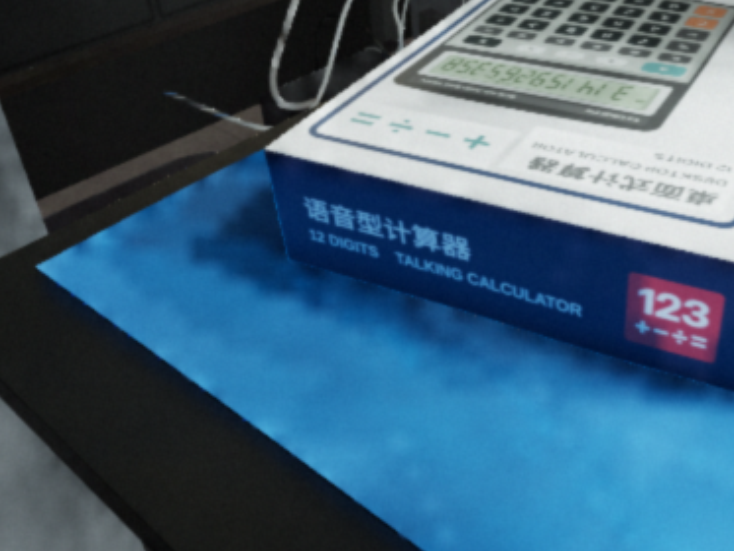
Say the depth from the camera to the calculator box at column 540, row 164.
0.22 m

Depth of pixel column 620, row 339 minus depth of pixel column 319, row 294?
-0.04 m

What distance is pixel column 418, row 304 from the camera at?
0.24 m

